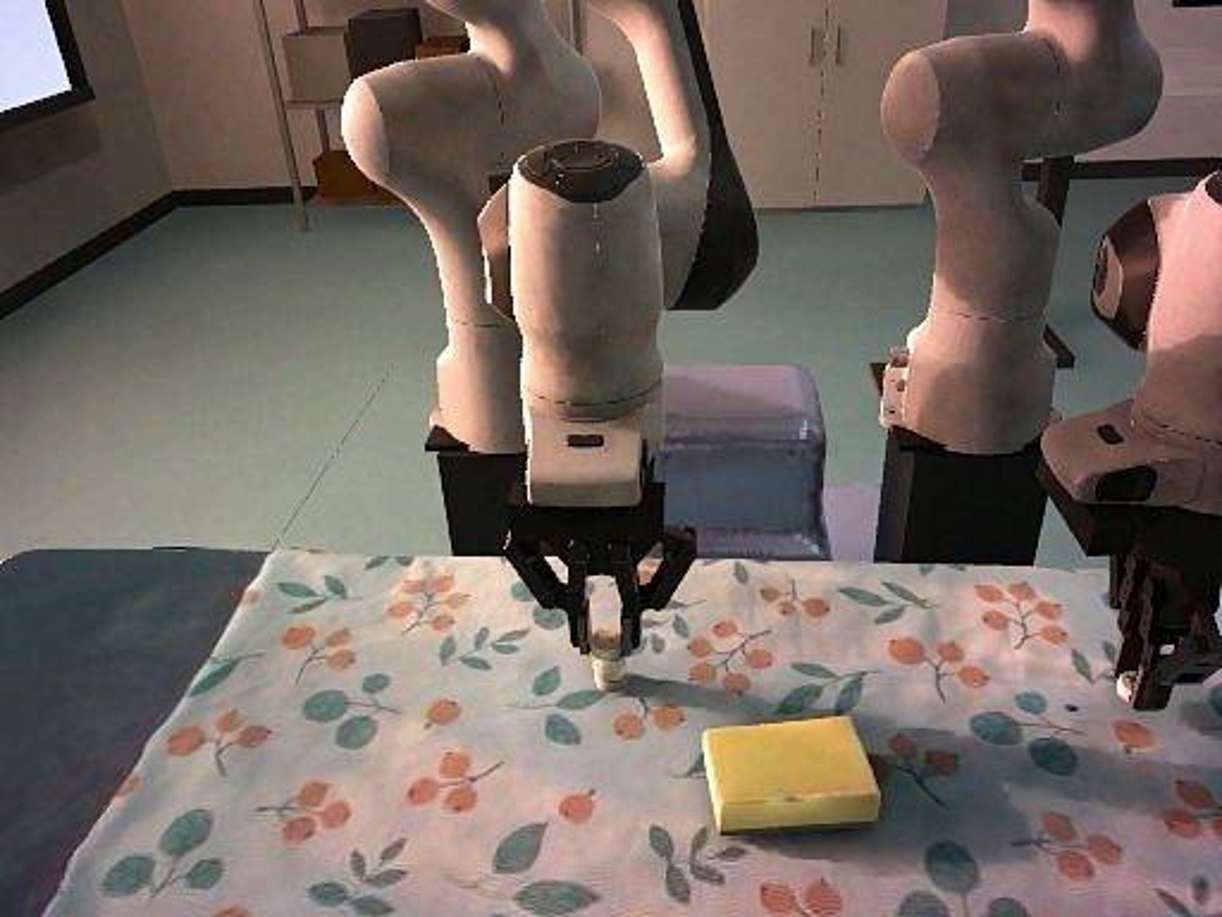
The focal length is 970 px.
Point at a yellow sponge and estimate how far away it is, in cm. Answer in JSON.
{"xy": [800, 758], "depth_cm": 61.3}
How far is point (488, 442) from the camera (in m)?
1.03
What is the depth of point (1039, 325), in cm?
94.2
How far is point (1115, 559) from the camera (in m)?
0.67
